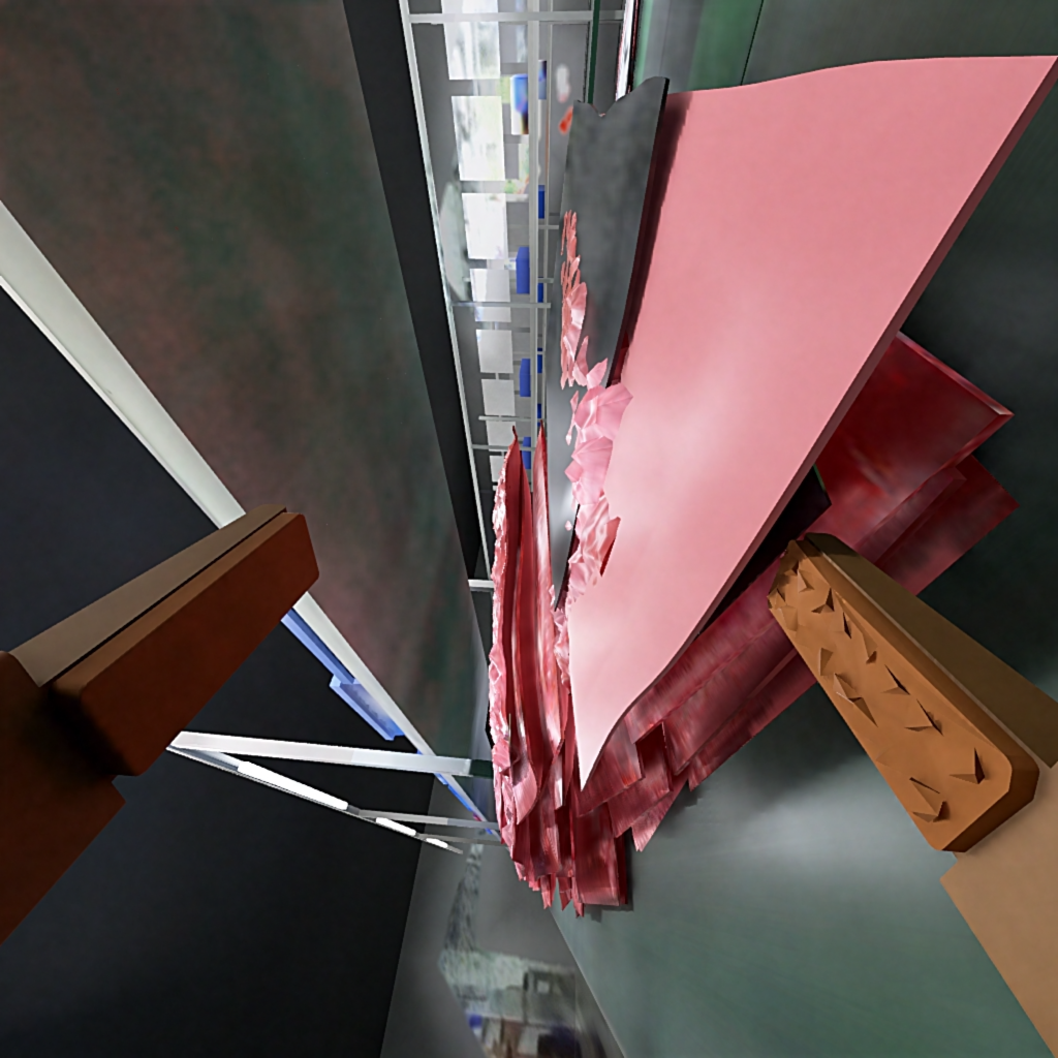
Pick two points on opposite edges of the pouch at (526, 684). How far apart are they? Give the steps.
True size ≈ 28.7 cm
Edge pixels: (525, 470), (528, 814)
Size in pixels = √((528 - 525)² + (814 - 470)²) = 344 px
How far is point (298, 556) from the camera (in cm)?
6.4
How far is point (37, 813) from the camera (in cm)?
3.5
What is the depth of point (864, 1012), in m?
0.10
